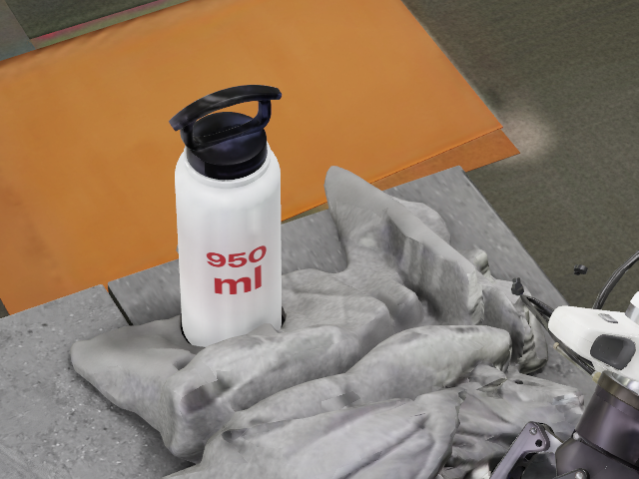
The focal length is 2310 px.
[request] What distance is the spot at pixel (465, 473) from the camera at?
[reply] Approximately 193 centimeters.
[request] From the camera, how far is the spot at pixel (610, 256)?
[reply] Approximately 354 centimeters.
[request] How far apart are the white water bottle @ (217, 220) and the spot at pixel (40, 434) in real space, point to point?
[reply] Approximately 26 centimeters.
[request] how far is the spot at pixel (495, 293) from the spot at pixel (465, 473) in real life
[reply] Approximately 21 centimeters.
